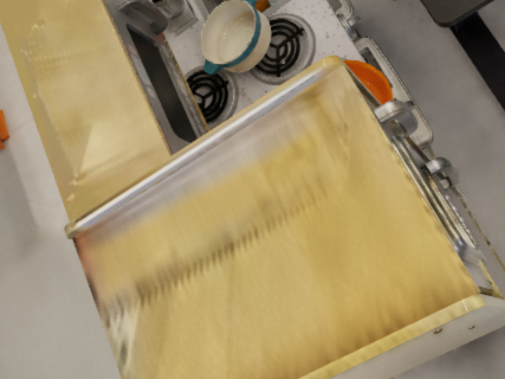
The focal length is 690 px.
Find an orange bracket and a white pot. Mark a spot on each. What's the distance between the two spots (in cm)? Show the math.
Orange bracket: at (1, 126), depth ~ 232.6 cm
White pot: at (232, 32), depth ~ 130.1 cm
Difference across the image ~ 70.7 cm
Depth difference = 232.6 - 130.1 = 102.5 cm
Distance = sqrt(difference across the image**2 + depth difference**2) = sqrt(70.7**2 + 102.5**2) = 124.5 cm
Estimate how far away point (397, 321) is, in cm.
64.7
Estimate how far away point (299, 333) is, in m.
0.69
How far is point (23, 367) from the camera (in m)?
2.10
